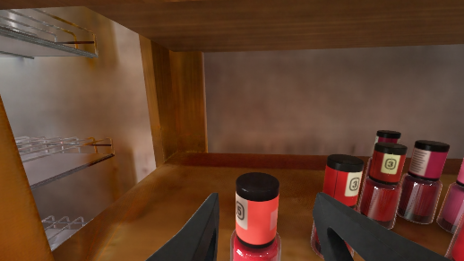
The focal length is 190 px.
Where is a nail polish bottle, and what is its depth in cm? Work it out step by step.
Pixel: (420, 195)
Opposite edges: (413, 222), (422, 179)
Apparent size = √((422 - 413)² + (222 - 179)²) = 44 px
Physical size ≈ 4.1 cm
Depth = focal length × physical size / apparent size = 190 × 4.1 / 44 = 17.7 cm
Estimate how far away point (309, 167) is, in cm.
31.0
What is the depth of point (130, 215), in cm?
18.8
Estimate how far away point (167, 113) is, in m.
0.349
